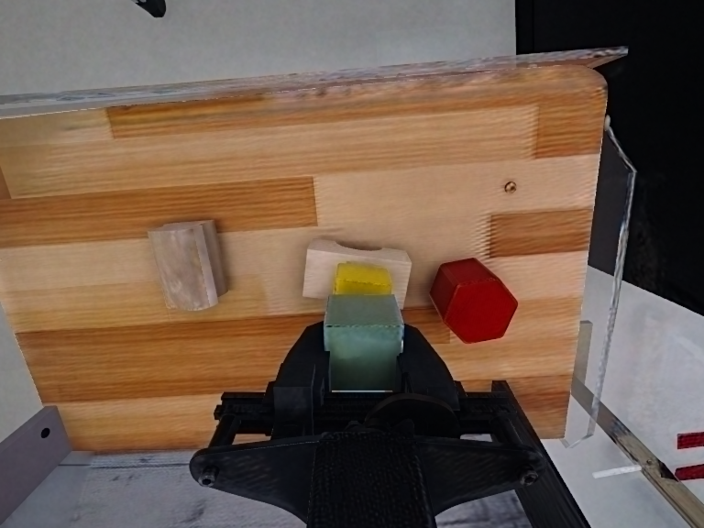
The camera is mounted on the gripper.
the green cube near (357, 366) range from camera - 139 millimeters
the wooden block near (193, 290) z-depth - 209 millimeters
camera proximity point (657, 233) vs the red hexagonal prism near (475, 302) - the red hexagonal prism near (475, 302)
